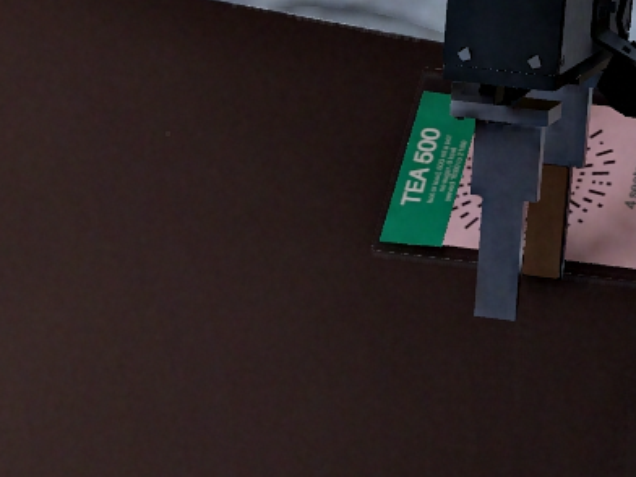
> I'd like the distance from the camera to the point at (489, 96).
4.2 feet.
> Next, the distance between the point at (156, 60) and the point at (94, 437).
0.7 feet.
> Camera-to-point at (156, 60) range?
4.9 feet.
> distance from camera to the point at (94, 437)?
4.5 feet.
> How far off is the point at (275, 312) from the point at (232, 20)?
0.6 feet.
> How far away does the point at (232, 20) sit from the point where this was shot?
4.9 feet.
